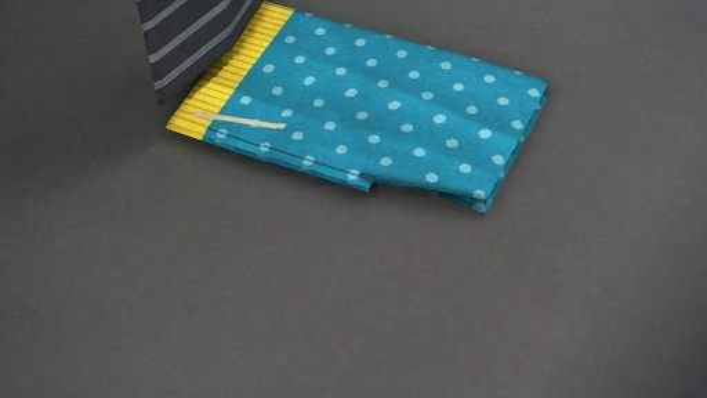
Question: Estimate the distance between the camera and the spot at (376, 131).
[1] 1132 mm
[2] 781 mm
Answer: 2

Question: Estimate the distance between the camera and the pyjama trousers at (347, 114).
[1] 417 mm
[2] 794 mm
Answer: 2

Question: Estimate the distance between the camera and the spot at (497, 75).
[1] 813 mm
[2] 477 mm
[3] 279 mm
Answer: 1

